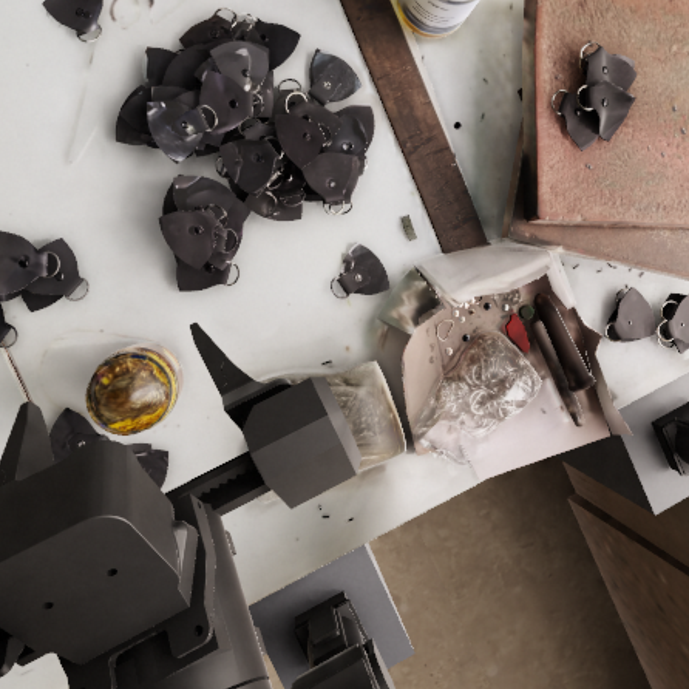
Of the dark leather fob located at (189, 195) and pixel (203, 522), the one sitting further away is the dark leather fob located at (189, 195).
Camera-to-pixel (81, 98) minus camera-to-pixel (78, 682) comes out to 33.5cm.
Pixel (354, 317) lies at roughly 59.5cm from the camera.
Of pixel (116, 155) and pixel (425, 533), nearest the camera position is pixel (116, 155).
